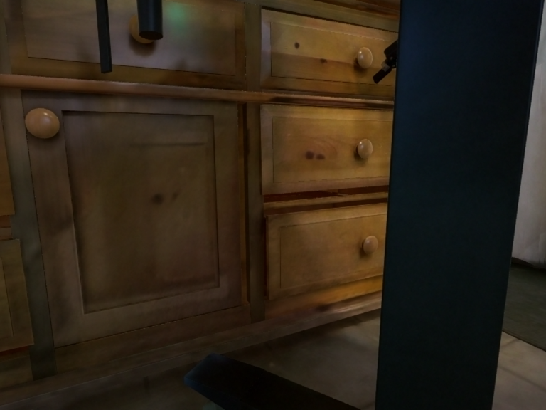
which farther the surface at 382,201 vs the drawer at pixel 335,134 = surface at 382,201
the surface at 313,82 distance from viewpoint (millimetres) = 686
the surface at 498,75 camera depth (millimetres) = 262
